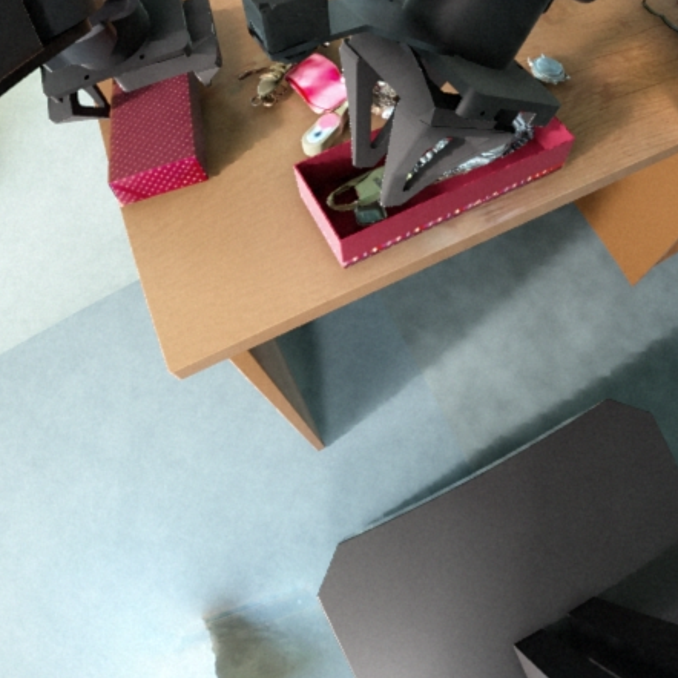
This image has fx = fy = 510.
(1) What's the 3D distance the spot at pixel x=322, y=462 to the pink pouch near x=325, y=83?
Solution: 0.771 metres.
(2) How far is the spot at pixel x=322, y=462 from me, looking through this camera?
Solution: 0.990 metres.
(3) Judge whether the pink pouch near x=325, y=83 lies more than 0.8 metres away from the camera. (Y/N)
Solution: N.
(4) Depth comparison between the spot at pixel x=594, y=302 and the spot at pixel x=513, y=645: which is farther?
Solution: The spot at pixel x=594, y=302.
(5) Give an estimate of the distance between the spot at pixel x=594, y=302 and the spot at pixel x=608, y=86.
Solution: 0.795 metres.
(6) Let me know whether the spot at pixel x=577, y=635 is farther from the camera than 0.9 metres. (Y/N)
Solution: N.
